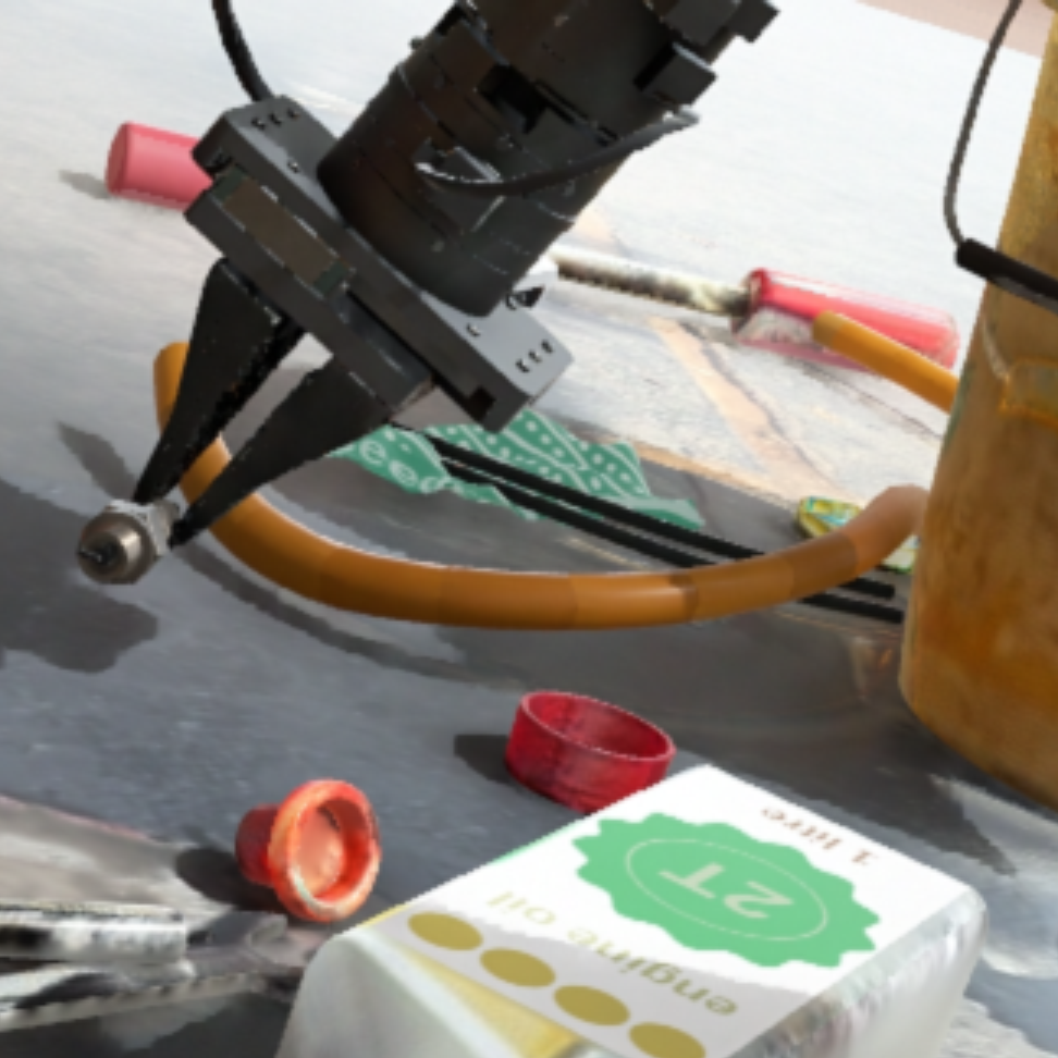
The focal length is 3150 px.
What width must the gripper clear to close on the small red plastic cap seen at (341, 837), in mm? 33 millimetres
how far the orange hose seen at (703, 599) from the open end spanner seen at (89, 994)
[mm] 316 millimetres
